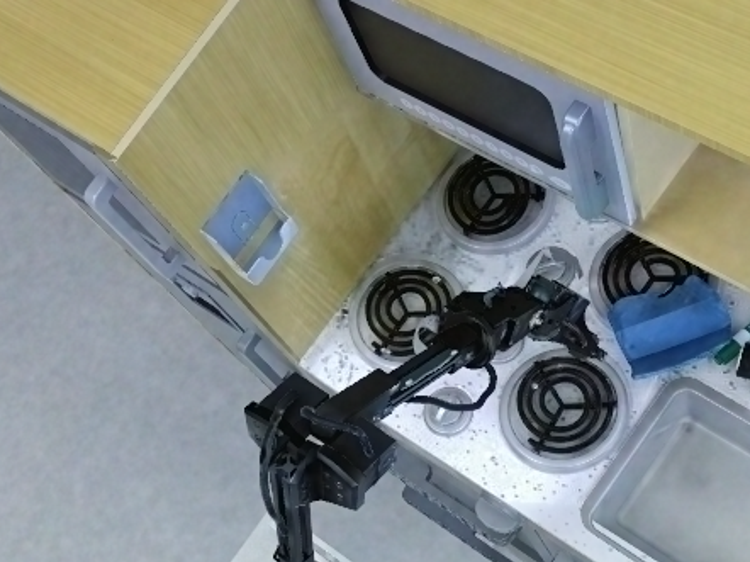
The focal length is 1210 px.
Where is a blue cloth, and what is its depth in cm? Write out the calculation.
Position in the image: (647, 328)
Edges: (617, 344), (726, 308)
Size in pixels = sqrt((726 - 617)^2 + (344 - 308)^2) = 115 px
Physical size: about 11.2 cm
Depth = focal length * physical size / size in pixels = 1210 * 11.2 / 115 = 117.8 cm
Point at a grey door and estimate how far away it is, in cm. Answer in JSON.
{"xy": [65, 168], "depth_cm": 116.8}
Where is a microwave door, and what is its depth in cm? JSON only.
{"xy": [481, 99], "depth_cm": 102.0}
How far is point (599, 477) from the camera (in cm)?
121.7
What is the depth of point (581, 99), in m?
0.885
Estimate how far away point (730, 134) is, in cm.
80.7
